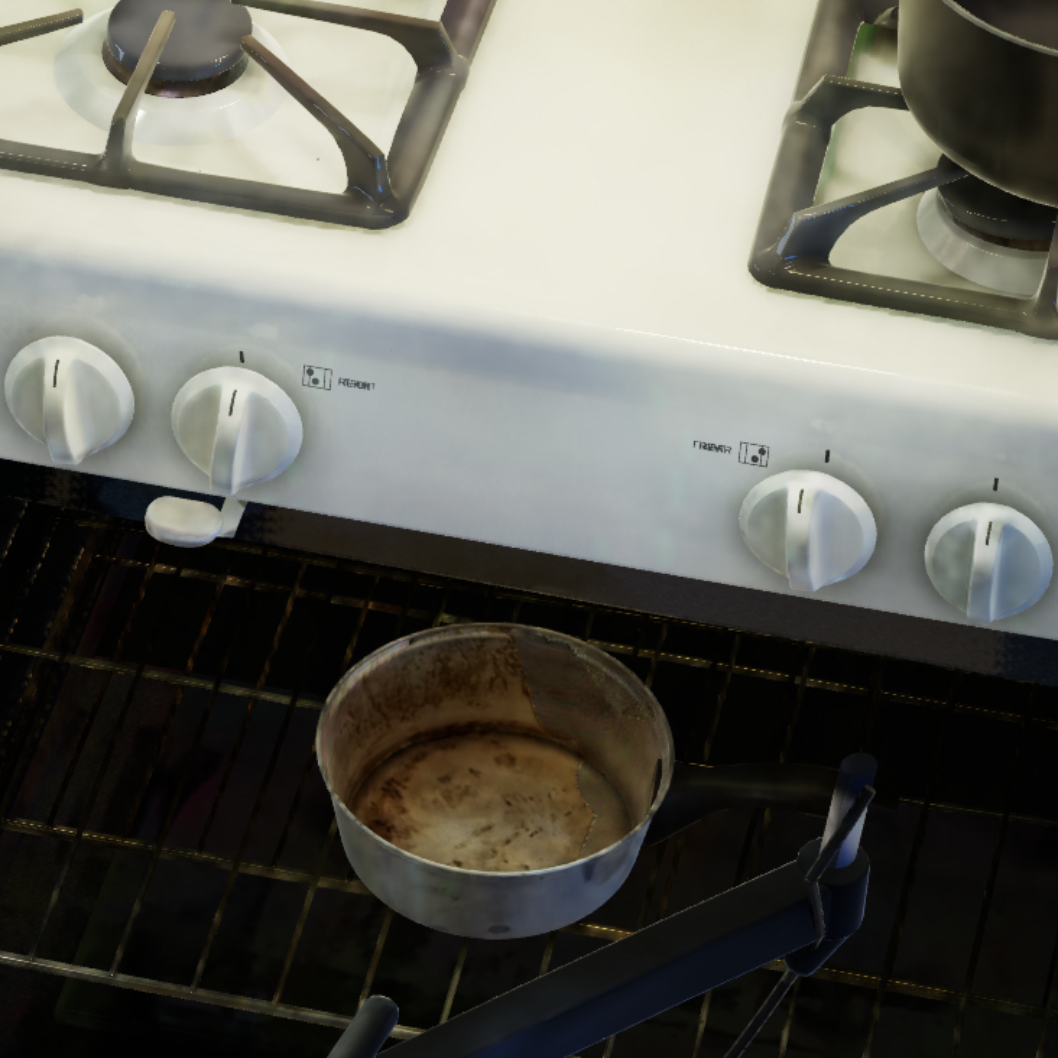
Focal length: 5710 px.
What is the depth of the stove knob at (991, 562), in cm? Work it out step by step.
Physical size ≈ 5.5 cm
Endpoints: (944, 516), (1033, 604)
Size in the image = sqrt((1033 - 944)^2 + (604 - 516)^2) = 125 px
Depth = focal length * physical size / size in the image = 5710 * 5.5 / 125 = 251.2 cm
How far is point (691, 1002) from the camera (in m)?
2.94
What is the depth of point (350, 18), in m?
2.56
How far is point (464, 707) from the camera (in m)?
2.71
